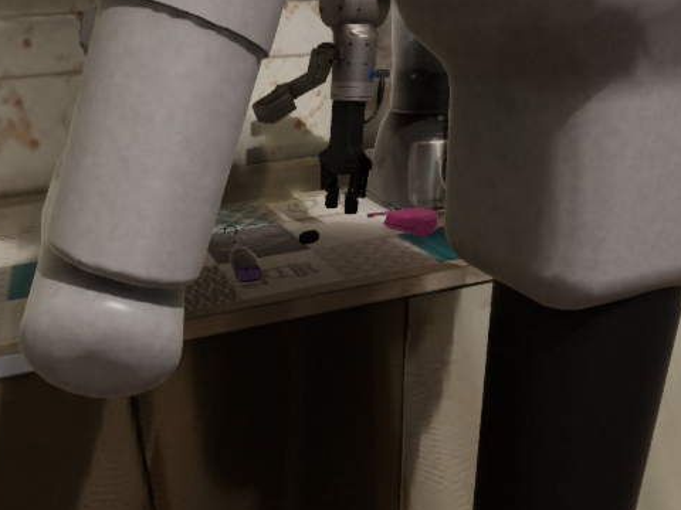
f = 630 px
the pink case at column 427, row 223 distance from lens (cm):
92.2
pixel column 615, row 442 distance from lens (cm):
47.0
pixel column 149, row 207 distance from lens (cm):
29.6
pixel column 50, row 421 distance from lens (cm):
65.8
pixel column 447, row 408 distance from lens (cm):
89.1
